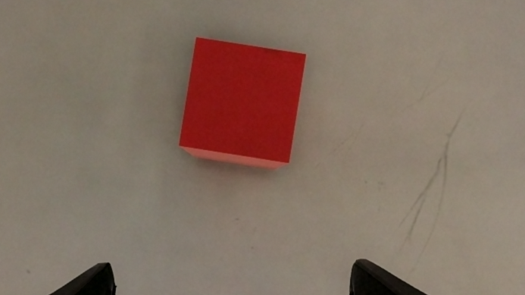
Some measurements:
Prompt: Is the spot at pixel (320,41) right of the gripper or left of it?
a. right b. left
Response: a.

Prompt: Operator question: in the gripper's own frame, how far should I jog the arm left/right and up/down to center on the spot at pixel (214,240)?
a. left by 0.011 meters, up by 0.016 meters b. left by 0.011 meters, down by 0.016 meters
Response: b.

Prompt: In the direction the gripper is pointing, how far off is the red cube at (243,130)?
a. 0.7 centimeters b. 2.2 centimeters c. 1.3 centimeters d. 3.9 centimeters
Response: d.

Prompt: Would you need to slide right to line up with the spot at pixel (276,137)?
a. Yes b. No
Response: a.

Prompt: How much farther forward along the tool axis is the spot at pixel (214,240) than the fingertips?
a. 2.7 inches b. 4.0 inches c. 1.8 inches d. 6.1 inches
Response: a.

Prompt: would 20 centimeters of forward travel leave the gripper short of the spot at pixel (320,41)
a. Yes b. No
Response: b.

